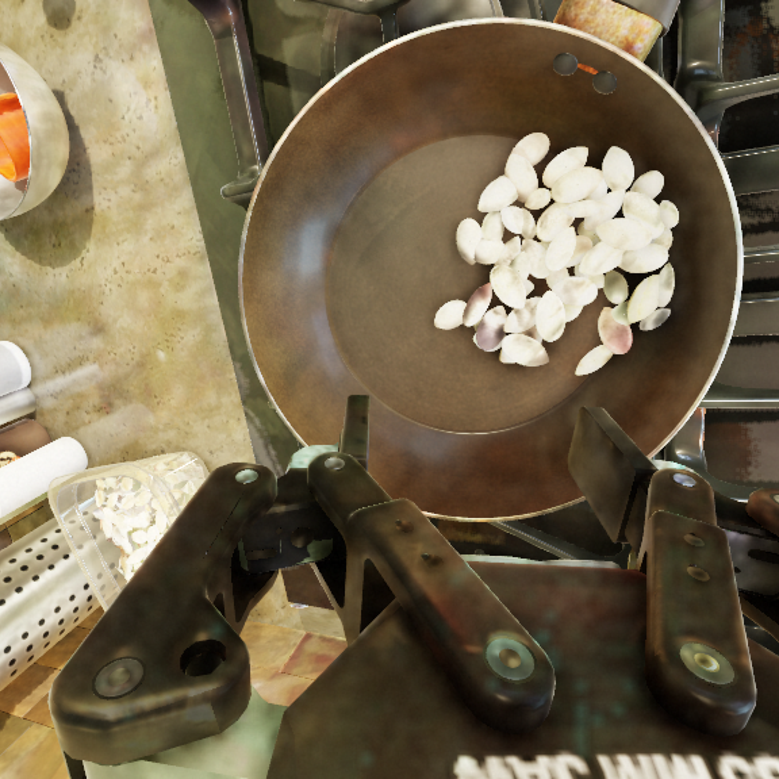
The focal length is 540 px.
Operator: Move the jaws to point at point (675, 215): how far each way? Use a full sentence.
Robot: In the plane normal to the approach direction, the tool must move to align with point (675, 215) by 3.6 inches to the right and 2.2 inches up.
Operator: Check whether point (510, 423) lies right of the TCP.
Robot: yep
Operator: Quick sanity check: is point (726, 65) closer than 6 inches to the end effector tips?
Robot: nope
Operator: Quick check: fingertips to point (510, 423), along the approach axis, how far? Use a full sentence.
Robot: The fingertips would draw even with point (510, 423) after a forward move of 3.4 inches.
Operator: Does the hand have to go higher or lower in its camera image to point at point (510, 423)? Use a full sentence.
Robot: Judging by the wrist camera, the tool tip reaches alignment with point (510, 423) by moving down.
